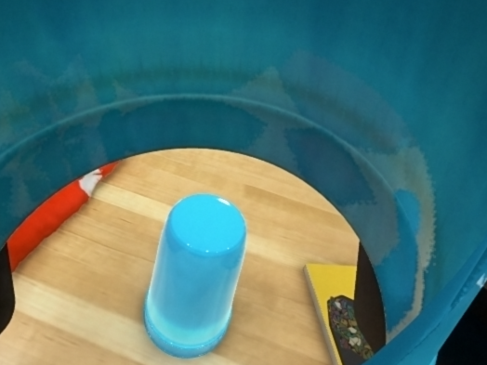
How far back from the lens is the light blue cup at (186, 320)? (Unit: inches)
around 8.8 inches
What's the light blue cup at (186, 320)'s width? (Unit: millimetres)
around 59 millimetres
